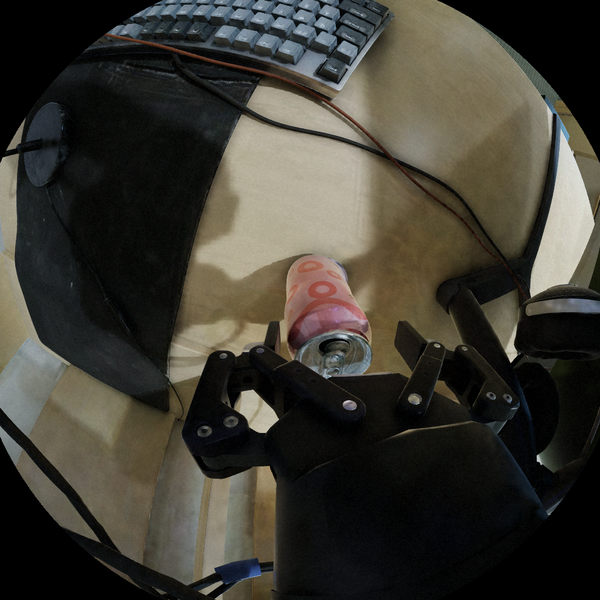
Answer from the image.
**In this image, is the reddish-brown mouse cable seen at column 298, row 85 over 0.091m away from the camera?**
yes

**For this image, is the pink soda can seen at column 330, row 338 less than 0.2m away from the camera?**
yes

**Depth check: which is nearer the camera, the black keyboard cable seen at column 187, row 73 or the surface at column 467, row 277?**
The black keyboard cable seen at column 187, row 73 sits closer.

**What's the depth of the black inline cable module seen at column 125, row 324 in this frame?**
0.238m, roughly.

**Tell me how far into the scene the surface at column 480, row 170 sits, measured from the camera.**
The surface at column 480, row 170 sits about 0.173m away.

